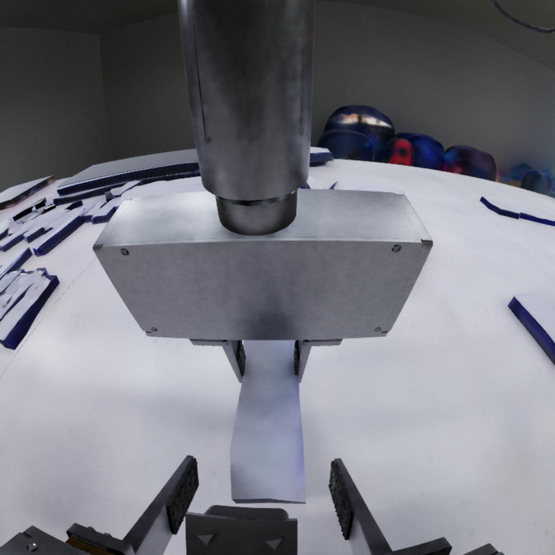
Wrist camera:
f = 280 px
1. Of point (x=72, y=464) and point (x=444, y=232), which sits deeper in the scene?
point (x=444, y=232)
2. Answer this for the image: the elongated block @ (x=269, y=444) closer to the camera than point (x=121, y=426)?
yes
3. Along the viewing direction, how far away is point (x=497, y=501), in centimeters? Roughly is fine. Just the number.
18
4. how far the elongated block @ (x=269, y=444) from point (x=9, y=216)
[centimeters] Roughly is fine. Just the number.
169
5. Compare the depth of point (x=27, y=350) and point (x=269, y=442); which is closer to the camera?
point (x=269, y=442)
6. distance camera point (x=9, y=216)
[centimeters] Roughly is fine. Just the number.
100
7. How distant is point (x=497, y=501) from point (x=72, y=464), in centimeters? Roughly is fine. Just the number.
49
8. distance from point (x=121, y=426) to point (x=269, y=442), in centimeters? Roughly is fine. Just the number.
21
